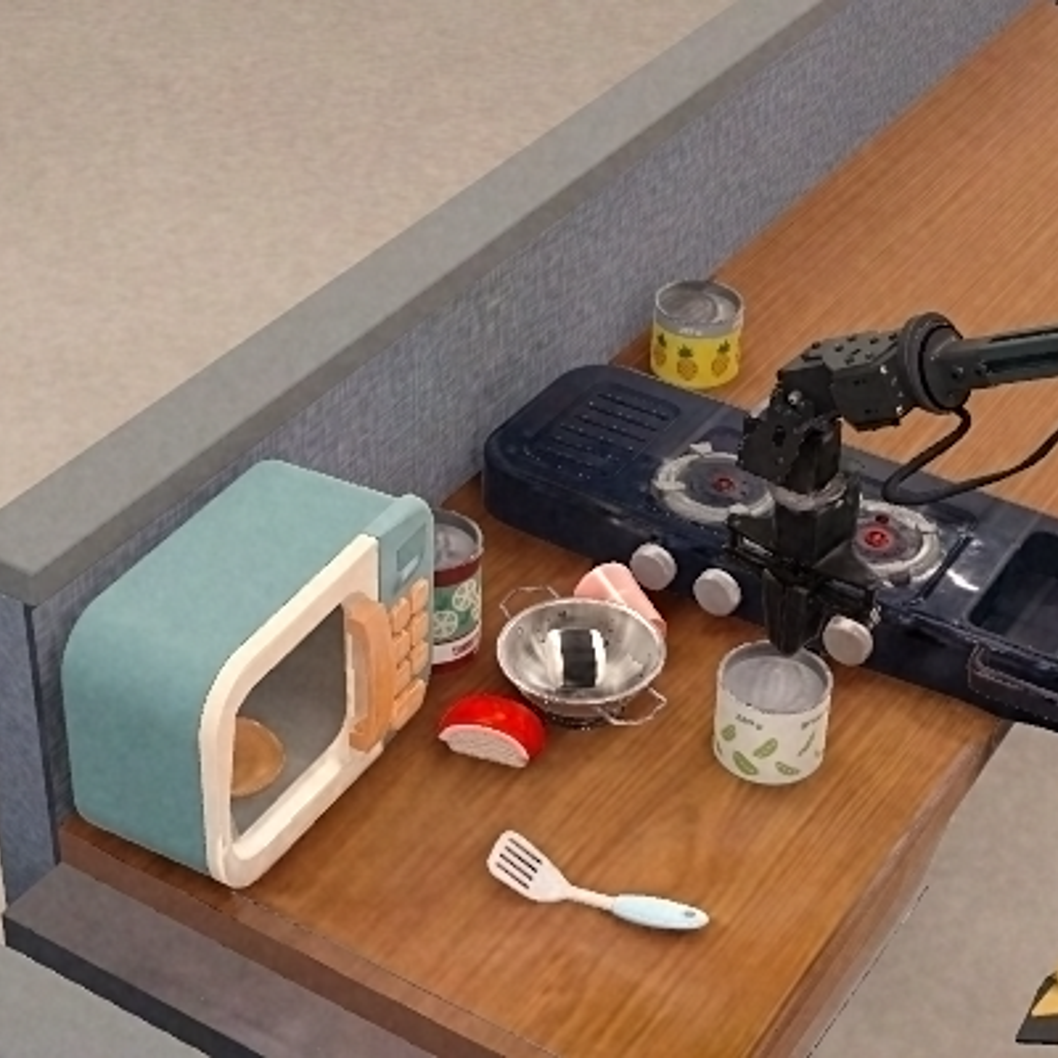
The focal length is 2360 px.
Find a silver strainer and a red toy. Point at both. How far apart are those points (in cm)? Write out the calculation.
Silver strainer: at (583, 707), depth ≈ 135.3 cm
Red toy: at (477, 726), depth ≈ 134.4 cm
Gap across the image ≈ 6.1 cm
Depth gap = 135.3 - 134.4 = 0.9 cm
Total distance = √(gap across the image² + depth gap²) = √(6.1² + 0.9²) = 6.2 cm
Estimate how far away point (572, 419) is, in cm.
157.8
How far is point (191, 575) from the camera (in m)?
1.25
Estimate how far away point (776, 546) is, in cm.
128.3
